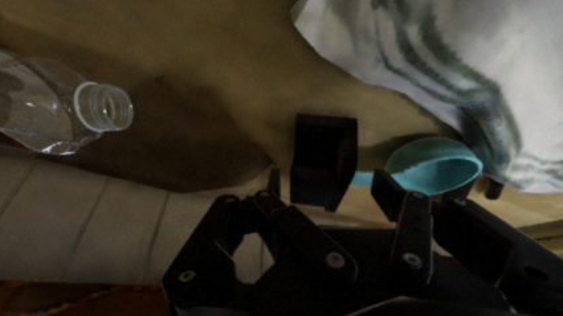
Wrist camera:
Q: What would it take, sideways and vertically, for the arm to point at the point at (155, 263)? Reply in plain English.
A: Centering the claw on the point at (155, 263) means moving it 8.2 inches to the left and 6.5 inches down.
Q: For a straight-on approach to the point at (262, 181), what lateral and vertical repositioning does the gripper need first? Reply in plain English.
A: The lateral and vertical move bringing the gripper in line with the point at (262, 181) is 2.4 inches to the left and 2.0 inches down.
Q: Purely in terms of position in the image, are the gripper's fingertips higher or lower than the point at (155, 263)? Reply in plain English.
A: In the image, the gripper's fingertips appear higher than the point at (155, 263).
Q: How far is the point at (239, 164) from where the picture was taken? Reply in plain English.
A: Along the camera's viewing axis, the point at (239, 164) is 9.1 inches out.
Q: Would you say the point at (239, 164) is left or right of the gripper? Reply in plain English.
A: Relative to the gripper, the point at (239, 164) is on the left.
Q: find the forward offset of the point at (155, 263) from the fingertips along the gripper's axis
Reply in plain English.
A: To be level with the point at (155, 263), the gripper must still advance 2.1 inches.
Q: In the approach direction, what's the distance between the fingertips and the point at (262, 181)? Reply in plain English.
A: Depth-wise, along the approach, the point at (262, 181) lies in front of the fingers by 3.3 inches.
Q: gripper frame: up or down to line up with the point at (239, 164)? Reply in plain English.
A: In gripper coordinates, the vertical direction toward the point at (239, 164) is down.
